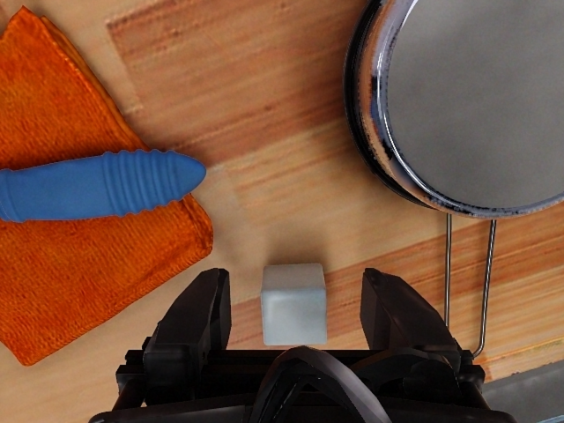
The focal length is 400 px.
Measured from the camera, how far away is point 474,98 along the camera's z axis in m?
0.121

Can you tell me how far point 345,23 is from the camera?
14.4cm

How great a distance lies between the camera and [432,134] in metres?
0.125

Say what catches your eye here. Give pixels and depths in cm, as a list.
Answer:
- spoon [57,200]: 14.2 cm
- light grey cube [292,312]: 15.2 cm

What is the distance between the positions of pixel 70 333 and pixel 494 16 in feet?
0.638

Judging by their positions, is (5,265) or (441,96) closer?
(441,96)

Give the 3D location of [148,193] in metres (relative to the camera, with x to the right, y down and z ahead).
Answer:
(-0.048, -0.007, 0.146)

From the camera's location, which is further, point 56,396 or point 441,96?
point 56,396

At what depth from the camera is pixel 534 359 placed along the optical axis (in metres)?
0.186

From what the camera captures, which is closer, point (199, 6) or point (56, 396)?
point (199, 6)

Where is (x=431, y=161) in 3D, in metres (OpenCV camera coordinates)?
(0.047, -0.016, 0.127)

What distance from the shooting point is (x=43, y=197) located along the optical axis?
14.2 cm

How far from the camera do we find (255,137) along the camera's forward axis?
0.512ft

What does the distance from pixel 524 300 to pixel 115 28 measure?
7.82 inches

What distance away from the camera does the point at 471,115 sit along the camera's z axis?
123 millimetres

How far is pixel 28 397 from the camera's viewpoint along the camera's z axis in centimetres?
19.3

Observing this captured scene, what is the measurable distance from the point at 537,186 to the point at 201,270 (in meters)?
0.129

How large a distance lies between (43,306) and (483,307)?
0.612ft
